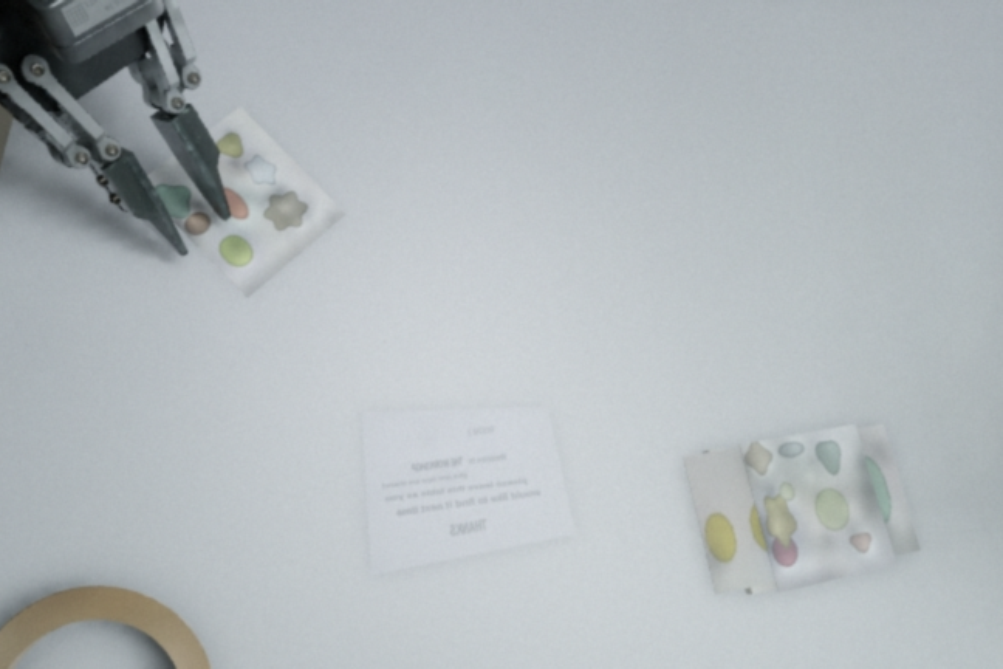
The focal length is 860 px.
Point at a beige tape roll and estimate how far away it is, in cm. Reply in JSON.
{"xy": [17, 637], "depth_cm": 34.5}
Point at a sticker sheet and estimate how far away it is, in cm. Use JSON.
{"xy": [838, 508], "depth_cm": 47.0}
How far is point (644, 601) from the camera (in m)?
0.441
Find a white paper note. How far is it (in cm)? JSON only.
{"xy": [427, 471], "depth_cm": 42.7}
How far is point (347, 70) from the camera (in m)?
0.480
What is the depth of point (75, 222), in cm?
42.0
